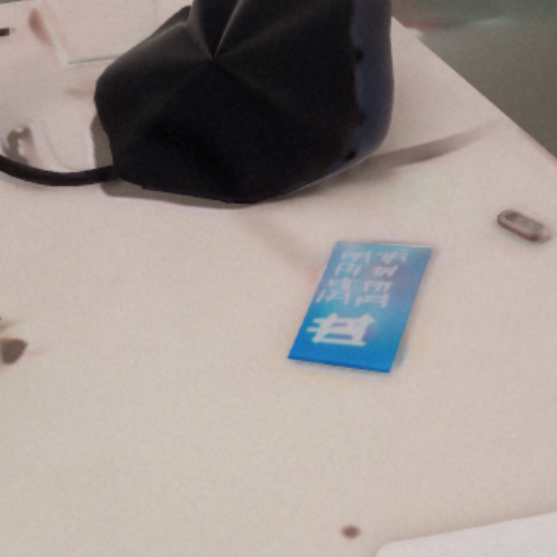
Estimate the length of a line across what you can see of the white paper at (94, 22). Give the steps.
True size ≈ 12.4 cm
Opposite edges: (50, 26), (153, 17)
Size in pixels = √((153 - 50)² + (26 - 17)²) = 103 px
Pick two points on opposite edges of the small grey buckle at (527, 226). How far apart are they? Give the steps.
True size ≈ 4.9 cm
Opposite edges: (499, 212), (546, 236)
Size in pixels = √((546 - 499)² + (236 - 212)²) = 53 px
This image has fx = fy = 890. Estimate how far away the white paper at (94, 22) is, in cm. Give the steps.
Distance from the camera = focal length × true size / size in pixels = 890 × 12.4 / 103 = 107.1 cm
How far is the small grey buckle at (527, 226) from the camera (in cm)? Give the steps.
Distance from the camera = focal length × true size / size in pixels = 890 × 4.9 / 53 = 82.3 cm
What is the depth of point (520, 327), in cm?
69.7
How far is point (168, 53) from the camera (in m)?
0.938
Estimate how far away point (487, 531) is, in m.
0.523
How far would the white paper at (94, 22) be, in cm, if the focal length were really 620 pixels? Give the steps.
Distance from the camera = focal length × true size / size in pixels = 620 × 12.4 / 103 = 74.6 cm
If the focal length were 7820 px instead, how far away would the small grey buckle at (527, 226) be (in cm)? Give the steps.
Distance from the camera = focal length × true size / size in pixels = 7820 × 4.9 / 53 = 723.0 cm
